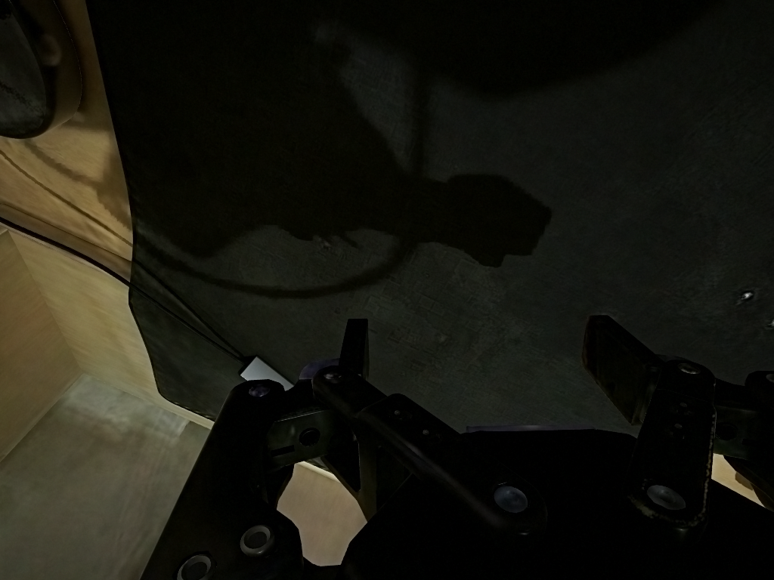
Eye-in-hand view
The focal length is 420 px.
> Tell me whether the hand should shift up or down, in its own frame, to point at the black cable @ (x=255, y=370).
down
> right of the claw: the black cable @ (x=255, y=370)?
no
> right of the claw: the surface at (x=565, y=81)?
yes
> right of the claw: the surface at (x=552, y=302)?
yes
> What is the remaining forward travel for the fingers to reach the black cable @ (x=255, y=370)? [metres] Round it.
0.13 m
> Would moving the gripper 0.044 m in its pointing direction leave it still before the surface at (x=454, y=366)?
yes
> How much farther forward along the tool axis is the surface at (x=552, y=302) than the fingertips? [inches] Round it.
2 in
